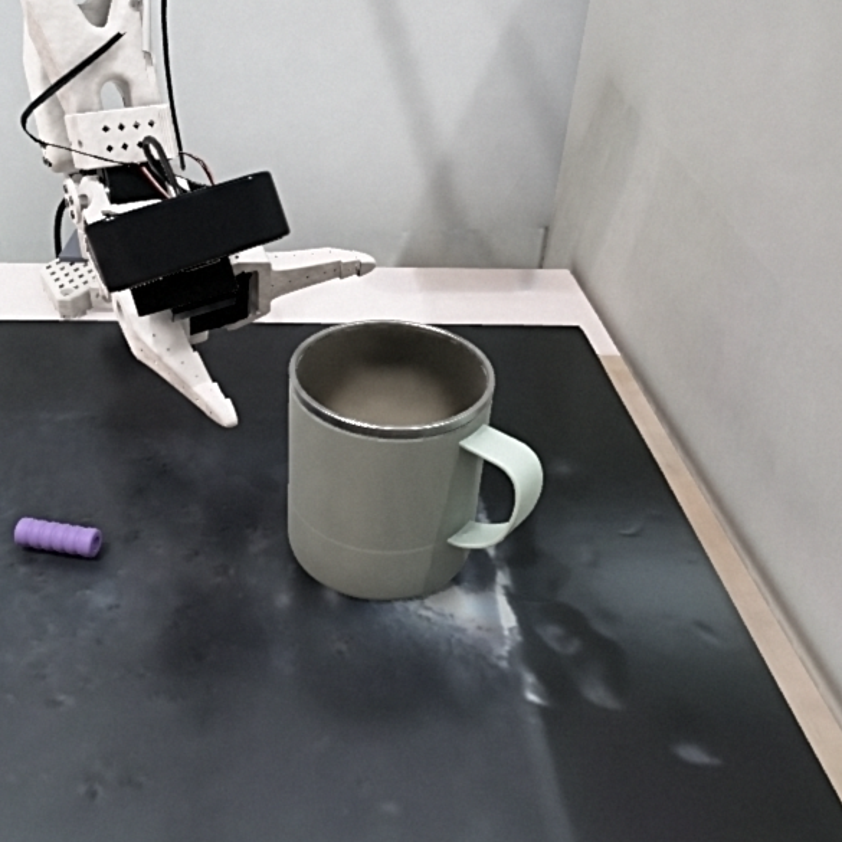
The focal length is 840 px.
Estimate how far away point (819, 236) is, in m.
0.34
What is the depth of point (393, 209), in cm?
71.3
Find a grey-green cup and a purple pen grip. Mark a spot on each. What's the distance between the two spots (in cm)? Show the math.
Grey-green cup: pixel (397, 409), depth ≈ 41.0 cm
Purple pen grip: pixel (72, 536), depth ≈ 37.6 cm
Difference in the image plane ≈ 15.8 cm
Depth difference = 41.0 - 37.6 = 3.4 cm
Straight-line distance = √(difference in the image plane² + depth difference²) = √(15.8² + 3.4²) = 16.2 cm
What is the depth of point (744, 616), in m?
0.37
